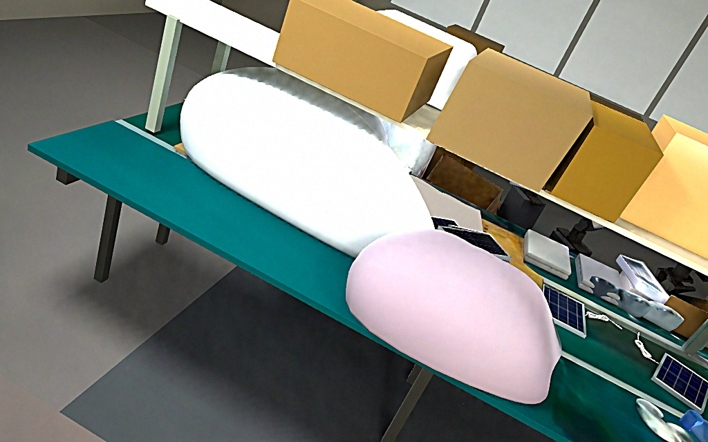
Q1. From the camera, how far is the white rectangular slab at pixel 556,260?
A1. Around 2.27 m.

Q2. Measure the straight-line distance from point 584,436 to point 367,383.
A2. Around 1.11 m.

Q3. Could you work out the distance between point 218,421 and the white rectangular slab at pixel 556,260?
A3. Around 1.43 m.

